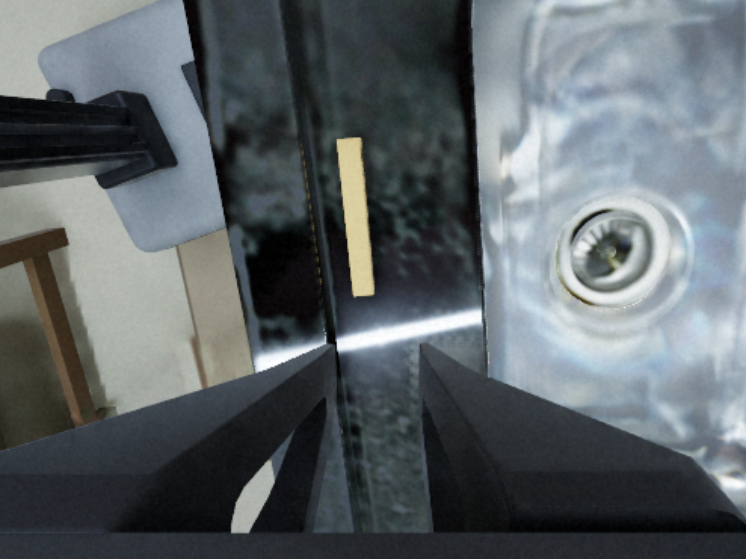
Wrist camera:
need to line up on the clothespin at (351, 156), how much each way
0.7 inches left, 1.9 inches up
Where's pixel (530, 346) relative to the claw, left or right?
right
How much more must the gripper move forward for its fingers to be level with the clothespin?
3.8 inches
how far forward must the claw go to be level with pixel (530, 346)
10.7 inches
